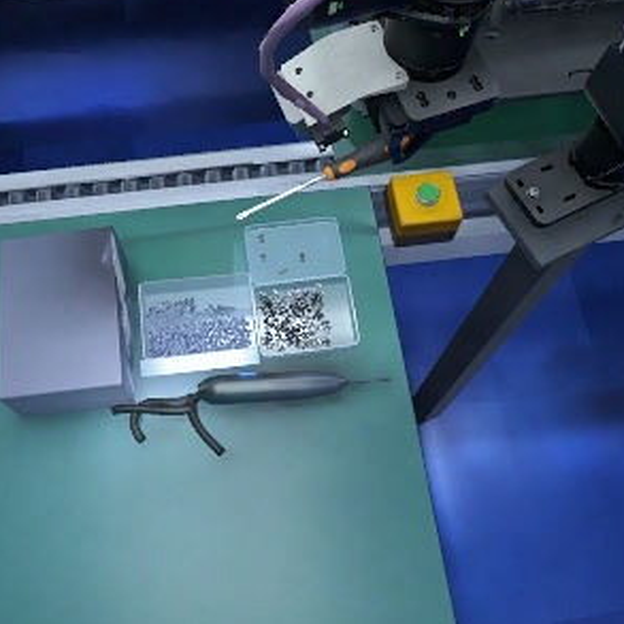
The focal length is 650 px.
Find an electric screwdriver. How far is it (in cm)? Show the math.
Pixel: (284, 390)
Opposite edges: (198, 391), (391, 378)
Size in the image = sqrt((391 - 198)^2 + (391 - 378)^2) = 193 px
Real size: about 21.8 cm
Distance from the camera = focal length * real size / size in the image = 650 * 21.8 / 193 = 73.4 cm
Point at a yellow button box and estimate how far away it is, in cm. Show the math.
Pixel: (424, 226)
Opposite edges: (385, 213), (459, 204)
Size in the image = sqrt((459 - 385)^2 + (213 - 204)^2) = 75 px
Real size: about 9.1 cm
Distance from the camera = focal length * real size / size in the image = 650 * 9.1 / 75 = 78.9 cm
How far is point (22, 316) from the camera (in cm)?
70.5
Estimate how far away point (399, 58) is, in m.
0.409
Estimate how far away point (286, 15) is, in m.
0.256
